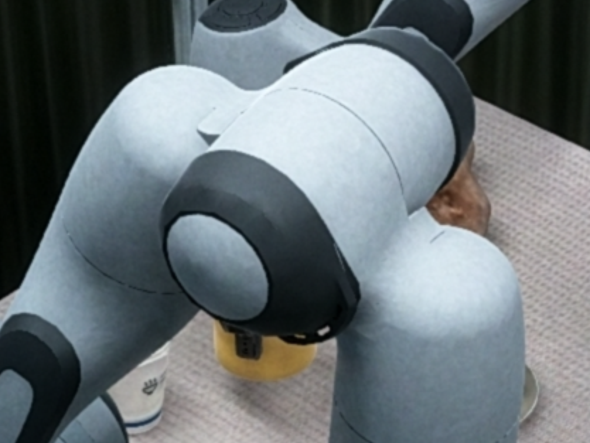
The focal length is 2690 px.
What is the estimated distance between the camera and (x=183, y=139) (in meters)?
1.530

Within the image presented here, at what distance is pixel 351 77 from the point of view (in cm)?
150.0

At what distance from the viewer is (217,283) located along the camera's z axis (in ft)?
4.738

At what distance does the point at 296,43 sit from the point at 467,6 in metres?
0.202

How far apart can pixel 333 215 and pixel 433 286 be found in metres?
0.074

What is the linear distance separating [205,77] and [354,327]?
0.586 ft

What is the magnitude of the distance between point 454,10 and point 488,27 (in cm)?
3.8

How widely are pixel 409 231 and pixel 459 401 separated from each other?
3.88 inches

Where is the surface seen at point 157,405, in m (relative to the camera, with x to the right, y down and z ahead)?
(-0.119, 0.160, 2.353)

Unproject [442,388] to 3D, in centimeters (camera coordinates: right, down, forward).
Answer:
(8.1, 9.3, 149.1)

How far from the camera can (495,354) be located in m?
1.493

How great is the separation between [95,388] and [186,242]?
217mm

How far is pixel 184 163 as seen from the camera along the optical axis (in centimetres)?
152.8

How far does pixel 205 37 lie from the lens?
2105 millimetres

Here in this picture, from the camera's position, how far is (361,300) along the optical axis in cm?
147.6

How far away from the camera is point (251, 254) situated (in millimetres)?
1429

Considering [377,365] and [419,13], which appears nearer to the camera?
[377,365]

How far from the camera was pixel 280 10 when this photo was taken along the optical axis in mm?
2104

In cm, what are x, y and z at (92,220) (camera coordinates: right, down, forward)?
(-11.7, -0.1, 157.2)
